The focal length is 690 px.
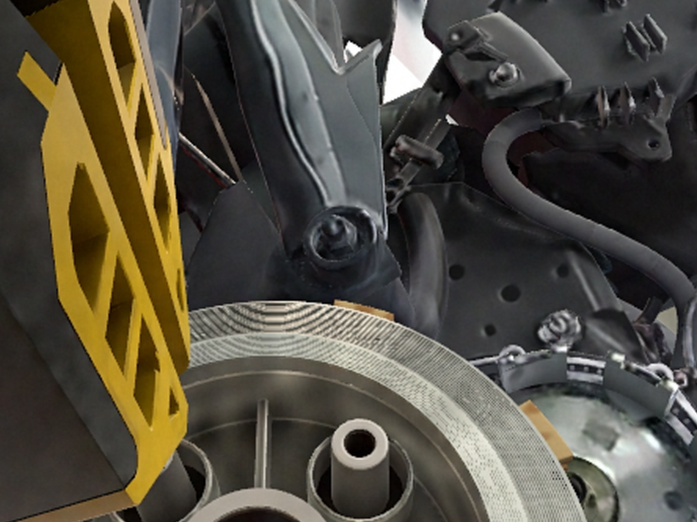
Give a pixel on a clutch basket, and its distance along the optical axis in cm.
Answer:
(674, 471), 29.3 cm

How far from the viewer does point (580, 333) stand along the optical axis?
0.37 metres

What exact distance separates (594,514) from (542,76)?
0.23 meters

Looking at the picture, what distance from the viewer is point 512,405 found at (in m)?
0.12

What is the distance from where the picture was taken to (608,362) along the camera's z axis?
0.29 meters

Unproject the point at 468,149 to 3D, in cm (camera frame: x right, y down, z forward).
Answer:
(9.5, -8.8, 55.8)

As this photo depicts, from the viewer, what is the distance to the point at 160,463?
0.263ft

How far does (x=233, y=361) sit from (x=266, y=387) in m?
0.01

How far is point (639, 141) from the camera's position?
387mm

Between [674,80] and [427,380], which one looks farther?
[674,80]

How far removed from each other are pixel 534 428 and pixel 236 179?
1.101ft

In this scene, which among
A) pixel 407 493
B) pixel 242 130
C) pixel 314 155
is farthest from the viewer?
pixel 242 130

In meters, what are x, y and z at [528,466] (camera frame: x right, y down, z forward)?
(0.030, 0.035, 0.115)

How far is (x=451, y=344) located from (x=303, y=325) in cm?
26.0

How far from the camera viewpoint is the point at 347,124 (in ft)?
1.10

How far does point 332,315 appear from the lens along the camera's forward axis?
0.14 m

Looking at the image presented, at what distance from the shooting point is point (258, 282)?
0.32 meters

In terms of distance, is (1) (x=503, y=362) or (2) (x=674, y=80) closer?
(1) (x=503, y=362)
